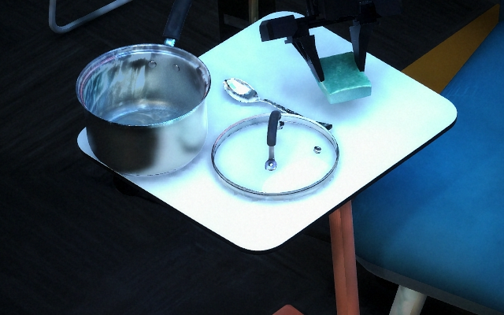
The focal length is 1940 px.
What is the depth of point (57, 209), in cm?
342.9
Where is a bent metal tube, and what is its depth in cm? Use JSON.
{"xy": [68, 27], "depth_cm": 382.4}
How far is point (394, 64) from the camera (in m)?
3.728
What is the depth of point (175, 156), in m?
2.501
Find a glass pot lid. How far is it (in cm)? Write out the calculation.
Position in the image: (251, 149)
Edges: (215, 171), (336, 141)
Apparent span = sqrt((336 - 215)^2 + (171 - 141)^2) = 125 px
Physical span ≈ 16.7 cm
Distance = focal length * physical span / apparent span = 1940 * 16.7 / 125 = 259.2 cm
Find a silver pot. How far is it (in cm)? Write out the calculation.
Position in the image: (138, 134)
Edges: (83, 107), (210, 77)
Apparent span = sqrt((210 - 83)^2 + (107 - 77)^2) = 130 px
Physical span ≈ 17.5 cm
Distance = focal length * physical span / apparent span = 1940 * 17.5 / 130 = 261.2 cm
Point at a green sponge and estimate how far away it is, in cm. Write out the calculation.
Position in the image: (349, 79)
Edges: (320, 89), (359, 69)
Apparent span = sqrt((359 - 320)^2 + (89 - 69)^2) = 44 px
Physical span ≈ 5.9 cm
Distance = focal length * physical span / apparent span = 1940 * 5.9 / 44 = 260.1 cm
